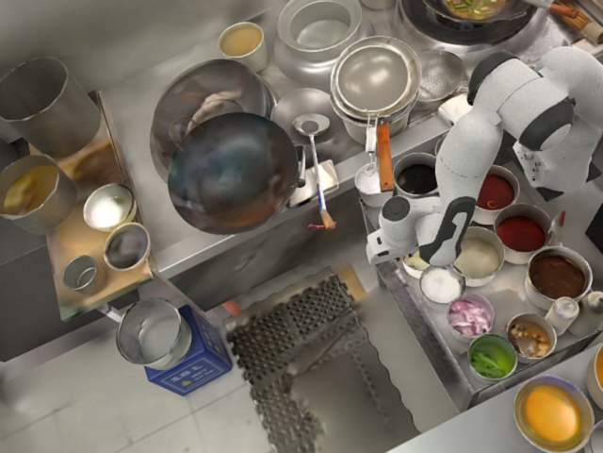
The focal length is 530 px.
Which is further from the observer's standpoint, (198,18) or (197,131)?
(198,18)

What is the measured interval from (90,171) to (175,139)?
0.355m

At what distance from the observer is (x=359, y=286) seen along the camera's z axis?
8.002ft

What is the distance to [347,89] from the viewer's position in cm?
182.2

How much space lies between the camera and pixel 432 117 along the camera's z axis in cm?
183.2

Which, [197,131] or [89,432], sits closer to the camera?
[197,131]

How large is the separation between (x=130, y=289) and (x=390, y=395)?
44.67 inches

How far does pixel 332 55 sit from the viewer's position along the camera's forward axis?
1.994 meters

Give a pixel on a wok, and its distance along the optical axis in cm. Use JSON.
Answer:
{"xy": [230, 183], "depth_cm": 181.4}

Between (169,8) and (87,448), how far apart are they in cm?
190.6

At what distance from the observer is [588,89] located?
1028 millimetres

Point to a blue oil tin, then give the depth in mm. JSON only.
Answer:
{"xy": [211, 355], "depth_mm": 2154}

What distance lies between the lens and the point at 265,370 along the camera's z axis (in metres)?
2.340

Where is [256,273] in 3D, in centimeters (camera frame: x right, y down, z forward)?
(-17.4, 18.2, 206.7)

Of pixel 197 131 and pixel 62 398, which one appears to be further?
pixel 62 398

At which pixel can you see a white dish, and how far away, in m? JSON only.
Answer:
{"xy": [113, 198], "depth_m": 1.933}

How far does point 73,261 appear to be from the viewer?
69.58 inches

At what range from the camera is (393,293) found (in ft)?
6.908

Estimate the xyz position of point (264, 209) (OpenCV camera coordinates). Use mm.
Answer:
(-121, -57, 1728)

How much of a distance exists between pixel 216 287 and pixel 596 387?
129.6cm
